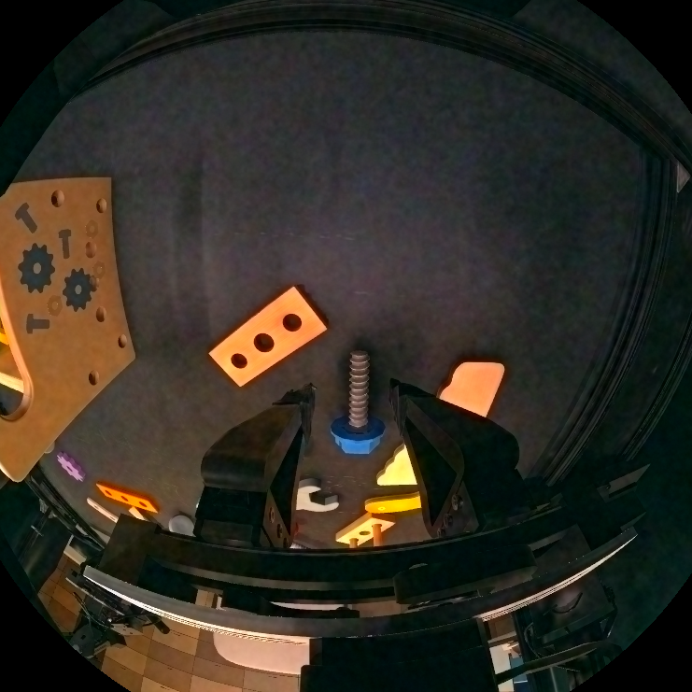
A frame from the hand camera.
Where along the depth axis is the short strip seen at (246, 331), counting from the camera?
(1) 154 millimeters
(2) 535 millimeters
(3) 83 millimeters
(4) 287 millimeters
1
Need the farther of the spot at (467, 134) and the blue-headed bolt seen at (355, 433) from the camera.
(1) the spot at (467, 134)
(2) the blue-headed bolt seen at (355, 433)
2
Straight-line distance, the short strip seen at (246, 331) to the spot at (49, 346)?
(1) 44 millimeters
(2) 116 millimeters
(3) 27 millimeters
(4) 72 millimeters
2
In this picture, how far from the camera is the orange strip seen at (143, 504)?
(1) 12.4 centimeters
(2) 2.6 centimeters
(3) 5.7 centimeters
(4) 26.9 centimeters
4
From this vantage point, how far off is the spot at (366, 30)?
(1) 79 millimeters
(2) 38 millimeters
1
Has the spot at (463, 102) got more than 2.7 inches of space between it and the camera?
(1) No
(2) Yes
2
